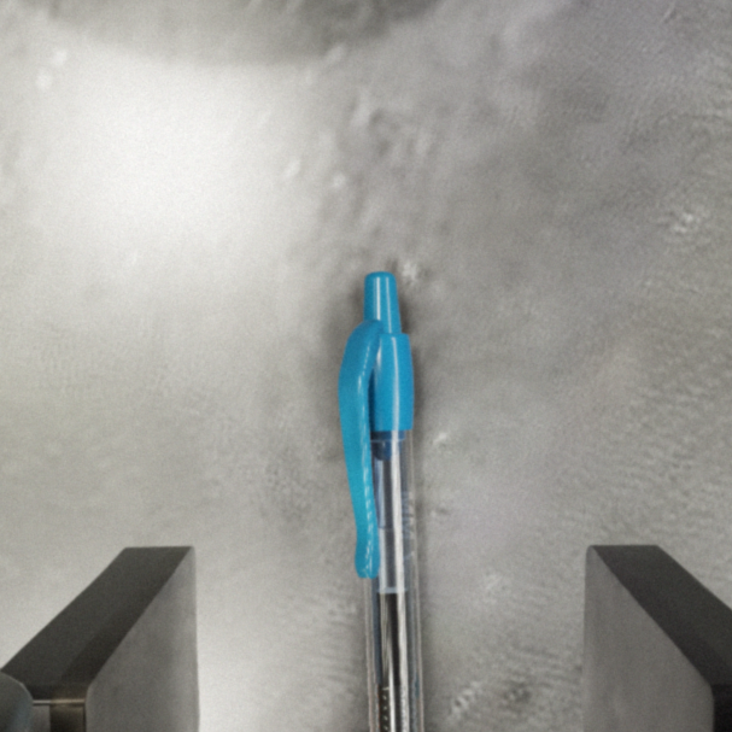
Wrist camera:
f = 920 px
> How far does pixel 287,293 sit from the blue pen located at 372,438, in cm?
approx. 3.3 centimetres
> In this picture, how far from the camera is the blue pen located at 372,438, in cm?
approx. 16.3 centimetres
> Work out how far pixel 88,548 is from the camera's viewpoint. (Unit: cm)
approx. 17.3 centimetres
